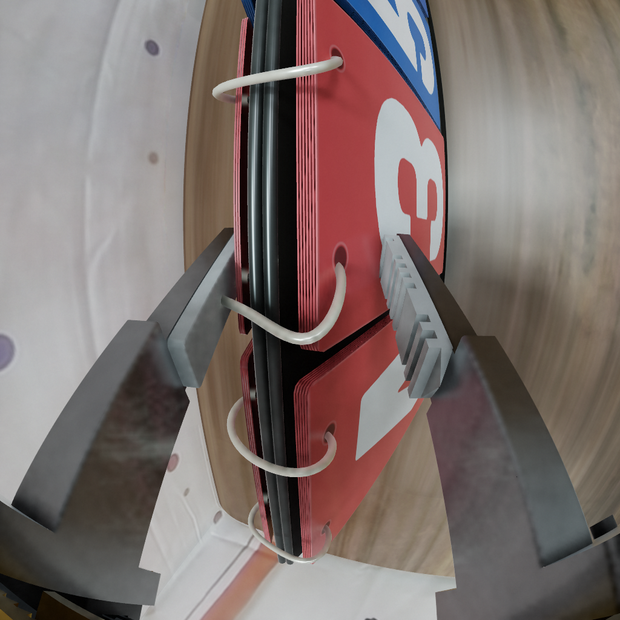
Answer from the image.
### Tell me the distance from the viewpoint to the surface at (616, 315).
13.6 centimetres

### Say whether the surface at (453, 230) is located less than 40 centimetres from the camera that shot this. (Y/N)
Y

### Answer this for the image: the surface at (398, 511) closer to the camera than the surface at (334, 474)? (Y/N)
N

